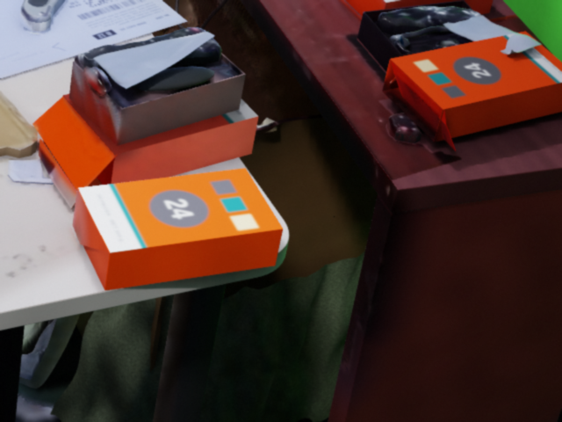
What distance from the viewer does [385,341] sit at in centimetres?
184.6

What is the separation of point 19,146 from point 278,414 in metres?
0.959

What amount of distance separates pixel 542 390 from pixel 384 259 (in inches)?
14.92

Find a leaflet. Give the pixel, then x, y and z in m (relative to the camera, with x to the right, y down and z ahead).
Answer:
(135,72), at (-0.135, -0.129, 1.530)

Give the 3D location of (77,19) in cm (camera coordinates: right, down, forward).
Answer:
(-22.0, -20.7, 178.0)

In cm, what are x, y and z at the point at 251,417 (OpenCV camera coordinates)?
(-4.3, 29.8, 238.3)

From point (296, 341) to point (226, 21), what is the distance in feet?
1.633

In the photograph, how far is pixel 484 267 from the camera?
1837mm

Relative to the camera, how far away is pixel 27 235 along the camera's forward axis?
58.50 inches

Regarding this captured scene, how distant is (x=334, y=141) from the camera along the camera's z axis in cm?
217.1

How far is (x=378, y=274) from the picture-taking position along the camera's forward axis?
1773 millimetres

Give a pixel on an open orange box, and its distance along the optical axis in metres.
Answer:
[165,156], 1.568 metres

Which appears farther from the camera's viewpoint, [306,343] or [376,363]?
[306,343]

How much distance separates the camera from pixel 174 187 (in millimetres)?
1504

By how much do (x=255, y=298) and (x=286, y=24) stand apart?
17.73 inches

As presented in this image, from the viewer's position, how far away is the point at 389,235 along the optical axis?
1.741 m

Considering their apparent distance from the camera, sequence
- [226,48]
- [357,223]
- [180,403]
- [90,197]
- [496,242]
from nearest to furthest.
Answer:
[90,197] < [180,403] < [496,242] < [357,223] < [226,48]

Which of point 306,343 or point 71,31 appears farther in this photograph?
point 306,343

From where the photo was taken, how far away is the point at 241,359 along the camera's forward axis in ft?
7.526
